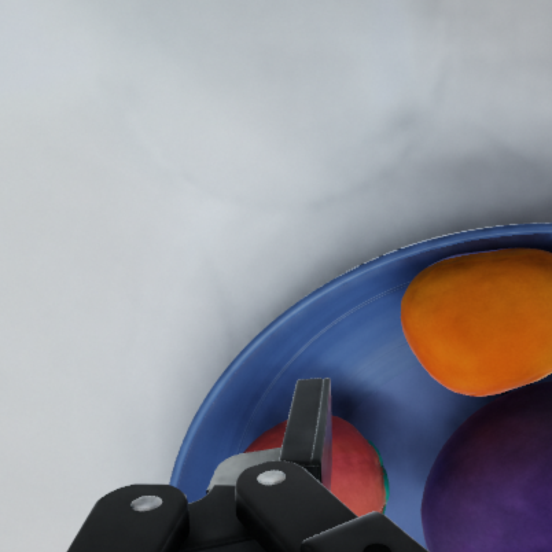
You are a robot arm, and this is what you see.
point <293, 186> minus the orange toy fruit at pixel <495, 348> depth:
5.0 cm
point <334, 129> camera depth:
25.0 cm
less depth (point <273, 495> vs point <328, 117>):
point <273, 495>
point <297, 257> observed depth:
26.5 cm
sensor-to-point <437, 105> distance:
24.4 cm
